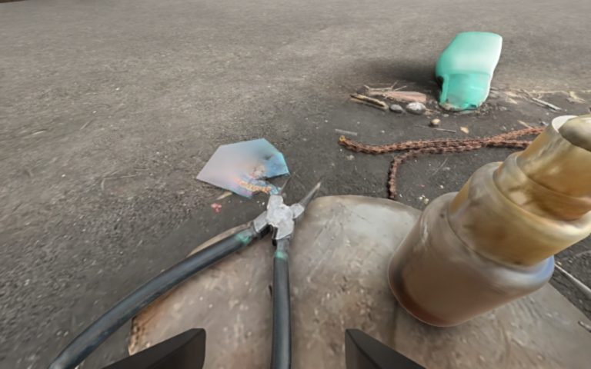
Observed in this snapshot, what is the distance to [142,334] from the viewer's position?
0.106 metres

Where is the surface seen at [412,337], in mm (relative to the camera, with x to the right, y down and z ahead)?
(55, 72, 105)

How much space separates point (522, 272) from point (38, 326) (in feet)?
0.858

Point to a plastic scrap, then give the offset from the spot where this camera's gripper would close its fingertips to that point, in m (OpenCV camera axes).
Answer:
(253, 166), offset (-0.041, -0.071, 0.185)

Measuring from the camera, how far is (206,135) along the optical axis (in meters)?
0.312

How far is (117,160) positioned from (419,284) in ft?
1.094

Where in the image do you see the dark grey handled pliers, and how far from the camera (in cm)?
[222,248], 12.5 cm

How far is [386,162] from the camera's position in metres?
0.306

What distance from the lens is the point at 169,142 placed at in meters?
0.298

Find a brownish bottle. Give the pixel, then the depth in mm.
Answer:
(482, 270), 70 mm

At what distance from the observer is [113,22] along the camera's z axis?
3.350 feet

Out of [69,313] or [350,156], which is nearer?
[69,313]

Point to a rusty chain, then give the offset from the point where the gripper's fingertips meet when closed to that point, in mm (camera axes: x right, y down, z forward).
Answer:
(391, 187), offset (117, -48, 191)

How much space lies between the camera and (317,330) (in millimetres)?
107

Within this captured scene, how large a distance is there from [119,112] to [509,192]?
0.539 m

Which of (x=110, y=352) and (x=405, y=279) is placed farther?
(x=110, y=352)

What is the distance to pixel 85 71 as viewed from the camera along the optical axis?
584 mm

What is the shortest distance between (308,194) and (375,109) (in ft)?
1.032

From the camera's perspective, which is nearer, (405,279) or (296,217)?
(405,279)

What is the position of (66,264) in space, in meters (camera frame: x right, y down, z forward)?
(-0.181, 0.063, 0.177)

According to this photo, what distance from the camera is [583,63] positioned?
52.9cm
